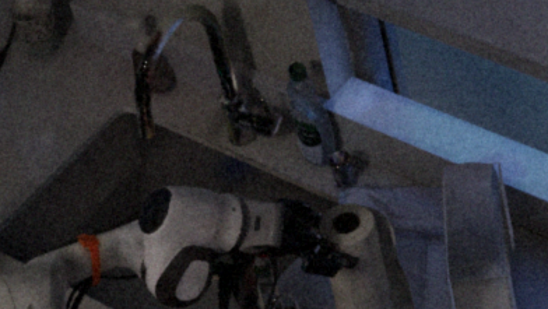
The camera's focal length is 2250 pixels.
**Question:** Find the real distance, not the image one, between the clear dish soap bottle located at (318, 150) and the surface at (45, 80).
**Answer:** Roughly 0.66 m.

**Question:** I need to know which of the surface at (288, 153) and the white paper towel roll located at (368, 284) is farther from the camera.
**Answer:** The surface at (288, 153).

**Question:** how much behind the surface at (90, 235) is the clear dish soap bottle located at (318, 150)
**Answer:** Roughly 0.79 m.

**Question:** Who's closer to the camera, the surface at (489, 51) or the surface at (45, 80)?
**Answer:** The surface at (489, 51).

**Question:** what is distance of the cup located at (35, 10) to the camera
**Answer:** Roughly 4.50 m.

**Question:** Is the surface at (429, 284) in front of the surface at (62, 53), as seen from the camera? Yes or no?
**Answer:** Yes.

